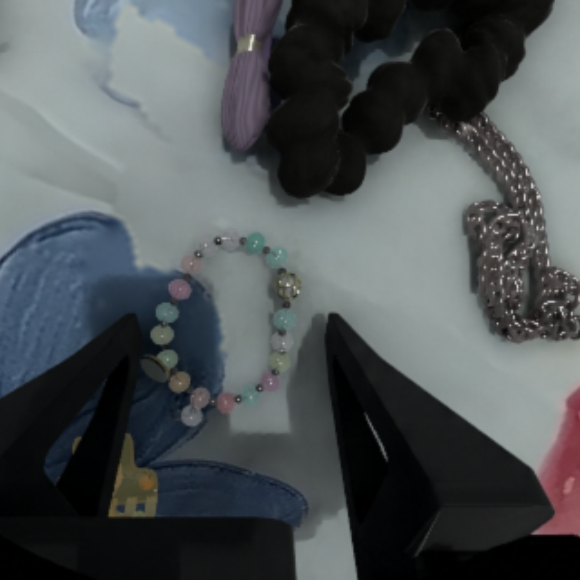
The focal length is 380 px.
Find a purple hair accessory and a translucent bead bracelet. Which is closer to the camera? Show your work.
Purple hair accessory: pixel (252, 44), depth ≈ 11.3 cm
Translucent bead bracelet: pixel (151, 363), depth ≈ 13.9 cm
Compare the depths: 11.3 < 13.9
Closer to the camera: purple hair accessory
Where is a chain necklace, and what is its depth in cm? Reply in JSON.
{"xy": [502, 289], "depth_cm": 13.9}
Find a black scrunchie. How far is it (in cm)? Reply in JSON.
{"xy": [327, 37], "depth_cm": 9.9}
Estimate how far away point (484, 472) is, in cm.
6.3
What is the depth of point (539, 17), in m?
0.110
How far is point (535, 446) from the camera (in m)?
0.152
